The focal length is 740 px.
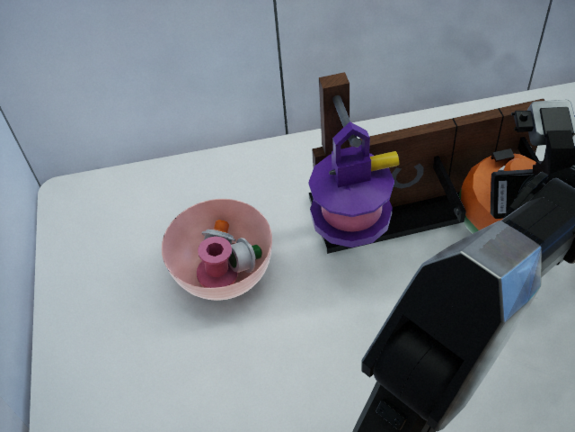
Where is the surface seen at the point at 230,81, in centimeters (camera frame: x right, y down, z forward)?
(-8.3, -19.6, 108.0)

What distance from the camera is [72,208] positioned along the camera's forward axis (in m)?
1.11

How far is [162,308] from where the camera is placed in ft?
3.25

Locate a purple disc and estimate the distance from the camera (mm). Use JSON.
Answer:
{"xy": [315, 212], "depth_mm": 930}

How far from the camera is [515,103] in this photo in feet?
3.88

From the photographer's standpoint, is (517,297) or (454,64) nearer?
(517,297)

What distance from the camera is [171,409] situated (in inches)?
35.44

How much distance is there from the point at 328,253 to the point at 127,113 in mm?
362

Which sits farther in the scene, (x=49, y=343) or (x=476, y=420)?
(x=49, y=343)

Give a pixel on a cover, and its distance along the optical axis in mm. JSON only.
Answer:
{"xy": [352, 191], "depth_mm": 867}

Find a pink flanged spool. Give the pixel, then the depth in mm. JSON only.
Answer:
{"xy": [215, 271], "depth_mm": 975}

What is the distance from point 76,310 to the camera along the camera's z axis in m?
1.00

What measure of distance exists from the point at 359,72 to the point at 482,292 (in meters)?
0.64

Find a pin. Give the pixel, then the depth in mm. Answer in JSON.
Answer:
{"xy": [380, 164], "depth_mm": 867}

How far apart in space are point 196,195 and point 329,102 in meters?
0.32

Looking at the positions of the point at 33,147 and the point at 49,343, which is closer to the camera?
the point at 49,343

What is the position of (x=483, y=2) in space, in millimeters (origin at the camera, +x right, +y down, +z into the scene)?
(279, -304, 1052)

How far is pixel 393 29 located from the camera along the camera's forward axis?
106.1 centimetres

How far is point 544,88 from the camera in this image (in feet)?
3.93

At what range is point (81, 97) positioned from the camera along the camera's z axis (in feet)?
3.45

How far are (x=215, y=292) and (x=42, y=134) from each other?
38.3 centimetres
